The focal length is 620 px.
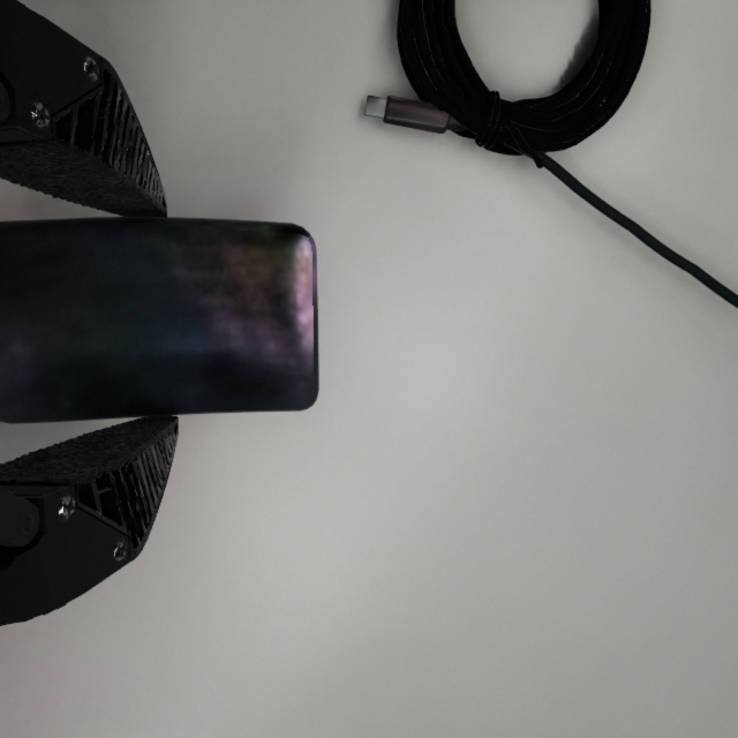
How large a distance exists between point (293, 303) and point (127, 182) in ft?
0.192

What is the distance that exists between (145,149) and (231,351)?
0.062 metres

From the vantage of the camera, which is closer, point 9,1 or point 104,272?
point 9,1

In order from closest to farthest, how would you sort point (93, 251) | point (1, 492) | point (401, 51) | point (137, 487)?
point (1, 492) < point (137, 487) < point (93, 251) < point (401, 51)

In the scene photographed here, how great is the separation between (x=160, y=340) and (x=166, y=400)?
0.75 inches

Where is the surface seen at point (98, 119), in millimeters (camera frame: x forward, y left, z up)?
(142, 62, 58)

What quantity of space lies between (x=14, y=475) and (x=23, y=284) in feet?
0.227

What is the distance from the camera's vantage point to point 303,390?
0.198 metres

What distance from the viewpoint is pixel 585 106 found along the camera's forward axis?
245 mm

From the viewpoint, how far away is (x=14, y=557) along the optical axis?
0.364 feet

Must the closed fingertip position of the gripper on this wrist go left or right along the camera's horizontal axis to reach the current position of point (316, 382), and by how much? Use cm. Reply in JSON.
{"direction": "right", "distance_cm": 4.8}

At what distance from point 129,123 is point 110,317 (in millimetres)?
57

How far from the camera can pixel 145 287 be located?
0.183 m

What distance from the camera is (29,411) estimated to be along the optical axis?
0.188 metres

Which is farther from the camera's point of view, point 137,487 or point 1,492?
point 137,487

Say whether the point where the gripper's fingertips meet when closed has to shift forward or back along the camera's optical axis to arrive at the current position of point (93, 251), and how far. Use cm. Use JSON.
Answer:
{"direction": "back", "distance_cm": 2.2}

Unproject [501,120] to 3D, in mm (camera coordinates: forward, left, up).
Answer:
(237, -51, 96)

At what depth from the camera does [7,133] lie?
0.117 meters

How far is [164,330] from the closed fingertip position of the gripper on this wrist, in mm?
15

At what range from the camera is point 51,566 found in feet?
0.395

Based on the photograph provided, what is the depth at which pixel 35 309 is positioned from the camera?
7.09 inches

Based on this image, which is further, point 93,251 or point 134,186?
point 93,251

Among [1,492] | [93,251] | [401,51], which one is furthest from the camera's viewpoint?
[401,51]

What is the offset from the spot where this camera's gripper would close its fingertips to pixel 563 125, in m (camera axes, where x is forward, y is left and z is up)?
(0.044, -0.142, 0.080)

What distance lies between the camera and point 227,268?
0.605ft

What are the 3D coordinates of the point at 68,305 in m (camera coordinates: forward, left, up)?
(0.181, 0.088, 0.019)

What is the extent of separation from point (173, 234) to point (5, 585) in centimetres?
10.6
